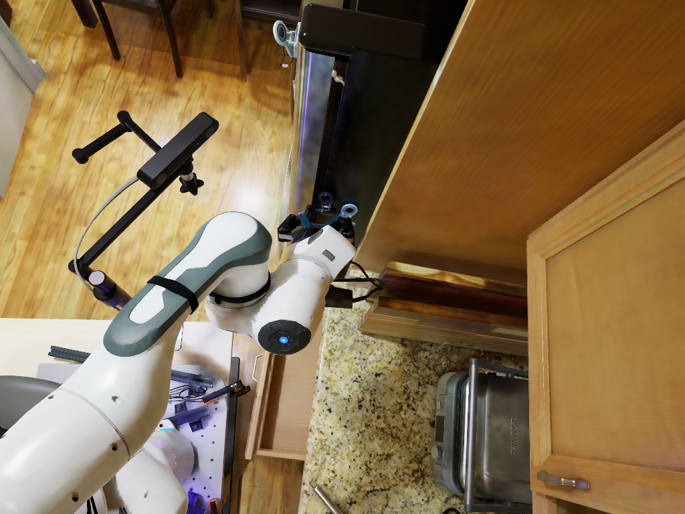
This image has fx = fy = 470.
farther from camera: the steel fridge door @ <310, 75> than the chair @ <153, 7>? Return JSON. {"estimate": false}
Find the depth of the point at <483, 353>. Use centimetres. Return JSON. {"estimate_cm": 133.8}
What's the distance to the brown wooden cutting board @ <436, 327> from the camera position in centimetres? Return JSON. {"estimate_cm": 112.8}
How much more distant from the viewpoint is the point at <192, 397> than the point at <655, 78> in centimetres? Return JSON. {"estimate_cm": 64.0}
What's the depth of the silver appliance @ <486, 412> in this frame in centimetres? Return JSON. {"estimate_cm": 113.8}
